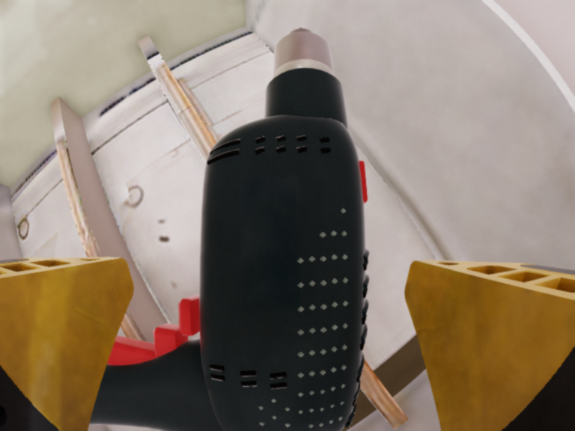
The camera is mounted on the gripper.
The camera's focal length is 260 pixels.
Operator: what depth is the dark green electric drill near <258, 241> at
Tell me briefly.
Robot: It's 0.091 m away.
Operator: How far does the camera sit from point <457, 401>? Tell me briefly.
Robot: It's roughly 0.043 m from the lens.
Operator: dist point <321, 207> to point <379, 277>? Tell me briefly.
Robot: That's roughly 0.126 m.
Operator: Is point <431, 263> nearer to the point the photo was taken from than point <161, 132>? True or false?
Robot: True.
